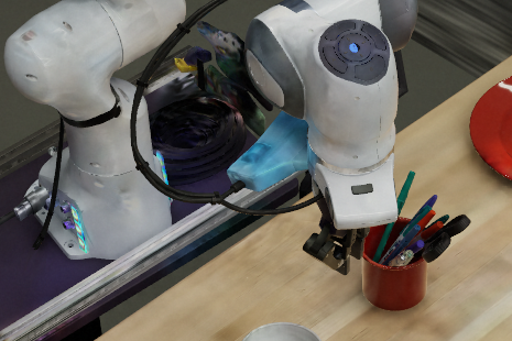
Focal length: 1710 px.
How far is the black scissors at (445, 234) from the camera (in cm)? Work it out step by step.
True span ~ 6.9 cm
Edges: (422, 257), (465, 215)
Apparent span = sqrt((465 - 422)**2 + (257 - 215)**2) = 60 px
Distance from the camera = focal length * true span / apparent span = 1710 * 6.9 / 60 = 196.7 cm
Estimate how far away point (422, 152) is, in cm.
229.2
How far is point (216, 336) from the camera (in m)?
2.083
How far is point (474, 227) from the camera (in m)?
2.179
